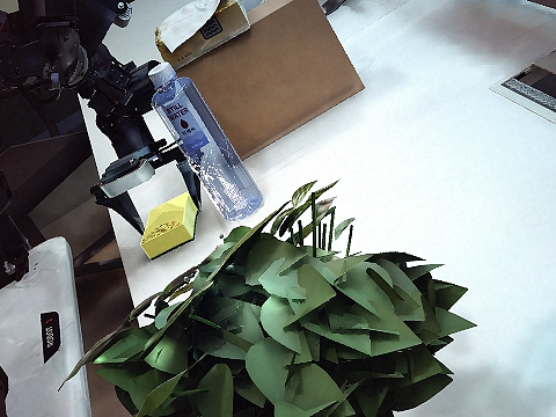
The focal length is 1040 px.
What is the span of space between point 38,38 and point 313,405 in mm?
647

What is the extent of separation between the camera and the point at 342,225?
87.1 centimetres

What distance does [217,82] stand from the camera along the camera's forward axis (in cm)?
153.1

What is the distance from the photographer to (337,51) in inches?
60.82

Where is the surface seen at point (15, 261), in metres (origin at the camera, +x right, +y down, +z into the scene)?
(-0.413, 0.083, 1.648)

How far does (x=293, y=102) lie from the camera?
1.560m

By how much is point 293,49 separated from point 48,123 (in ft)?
6.503

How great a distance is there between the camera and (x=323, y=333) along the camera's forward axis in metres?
0.650

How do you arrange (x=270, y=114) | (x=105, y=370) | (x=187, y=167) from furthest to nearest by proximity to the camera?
(x=270, y=114) → (x=187, y=167) → (x=105, y=370)

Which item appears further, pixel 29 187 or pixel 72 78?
pixel 29 187

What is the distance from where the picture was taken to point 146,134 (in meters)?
1.461

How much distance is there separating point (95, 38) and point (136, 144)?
0.245m

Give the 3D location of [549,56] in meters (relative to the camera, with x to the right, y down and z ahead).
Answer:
(0.351, -0.197, 1.337)

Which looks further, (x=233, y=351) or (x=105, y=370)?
(x=105, y=370)

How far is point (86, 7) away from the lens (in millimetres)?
1232

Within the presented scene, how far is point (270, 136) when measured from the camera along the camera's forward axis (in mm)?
1572

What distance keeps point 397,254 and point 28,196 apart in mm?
2439
